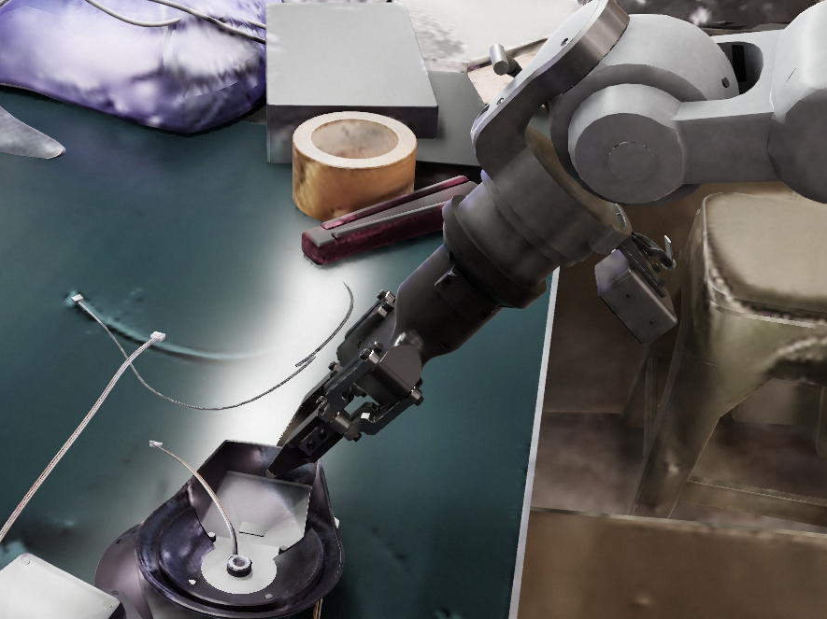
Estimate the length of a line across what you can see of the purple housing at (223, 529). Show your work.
Actual size ≈ 11.2 cm
Edge pixels: (139, 529), (337, 529)
Size in the image = 337 − 139 = 198 px
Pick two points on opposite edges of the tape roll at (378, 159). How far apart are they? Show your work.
Actual size ≈ 10.9 cm
Edge pixels: (292, 167), (414, 167)
Size in the image = 414 − 292 = 122 px
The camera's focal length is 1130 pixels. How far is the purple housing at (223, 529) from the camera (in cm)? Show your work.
Depth = focal length × actual size ÷ size in the image = 1130 × 11.2 ÷ 198 = 63.9 cm
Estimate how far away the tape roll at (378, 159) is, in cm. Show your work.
Depth = focal length × actual size ÷ size in the image = 1130 × 10.9 ÷ 122 = 101.0 cm
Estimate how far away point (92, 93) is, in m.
1.17
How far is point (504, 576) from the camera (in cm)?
67.3
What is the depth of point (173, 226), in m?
0.99
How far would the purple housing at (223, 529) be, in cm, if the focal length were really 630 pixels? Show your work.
Depth = focal length × actual size ÷ size in the image = 630 × 11.2 ÷ 198 = 35.6 cm
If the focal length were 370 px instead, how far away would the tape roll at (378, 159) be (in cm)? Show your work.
Depth = focal length × actual size ÷ size in the image = 370 × 10.9 ÷ 122 = 33.1 cm
